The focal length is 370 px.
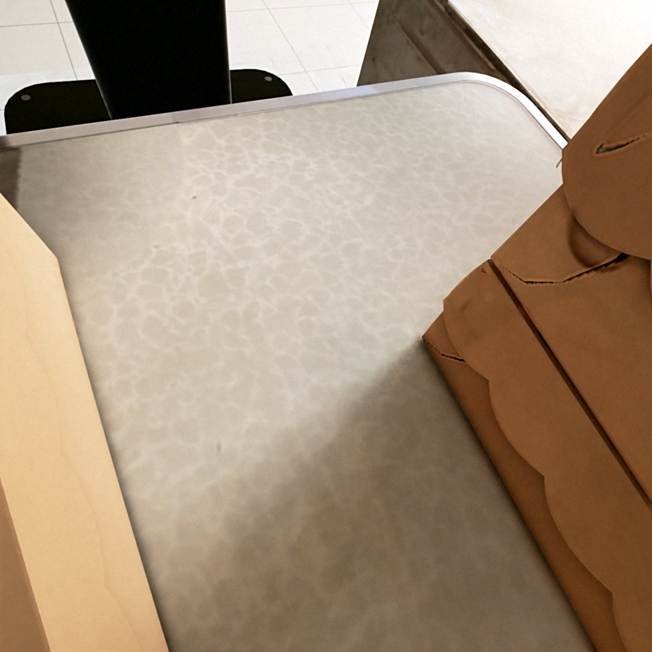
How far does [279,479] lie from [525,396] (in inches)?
4.34

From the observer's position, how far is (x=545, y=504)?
15.9 centimetres

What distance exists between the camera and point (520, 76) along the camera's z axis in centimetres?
33.6

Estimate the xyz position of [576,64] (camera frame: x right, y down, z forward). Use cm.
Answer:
(24.3, -25.3, 36.2)

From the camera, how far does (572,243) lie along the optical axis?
0.11 meters

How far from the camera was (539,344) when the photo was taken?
0.439ft

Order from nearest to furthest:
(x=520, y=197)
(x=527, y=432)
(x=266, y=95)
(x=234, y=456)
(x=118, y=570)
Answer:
(x=118, y=570) → (x=527, y=432) → (x=234, y=456) → (x=520, y=197) → (x=266, y=95)

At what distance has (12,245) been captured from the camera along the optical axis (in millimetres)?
144

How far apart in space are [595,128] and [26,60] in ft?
5.26

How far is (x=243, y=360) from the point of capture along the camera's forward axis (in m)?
0.19

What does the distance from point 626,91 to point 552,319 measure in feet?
0.22

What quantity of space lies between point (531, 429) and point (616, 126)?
0.10 metres

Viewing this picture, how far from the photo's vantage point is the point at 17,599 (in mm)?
78

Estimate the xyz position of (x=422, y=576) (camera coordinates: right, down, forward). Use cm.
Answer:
(4.2, 10.9, 16.2)

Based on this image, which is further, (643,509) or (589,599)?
(589,599)

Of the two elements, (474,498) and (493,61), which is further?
(493,61)

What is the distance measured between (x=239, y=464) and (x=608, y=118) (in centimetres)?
17.8

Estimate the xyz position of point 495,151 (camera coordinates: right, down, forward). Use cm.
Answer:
(13.1, -13.4, 28.8)

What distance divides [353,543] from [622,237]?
151 millimetres

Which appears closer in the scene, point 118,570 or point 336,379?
point 118,570

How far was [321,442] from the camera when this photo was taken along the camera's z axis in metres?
0.18

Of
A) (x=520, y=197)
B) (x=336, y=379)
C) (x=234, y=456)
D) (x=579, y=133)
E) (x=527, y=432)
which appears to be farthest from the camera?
(x=520, y=197)

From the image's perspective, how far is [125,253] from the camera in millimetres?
201
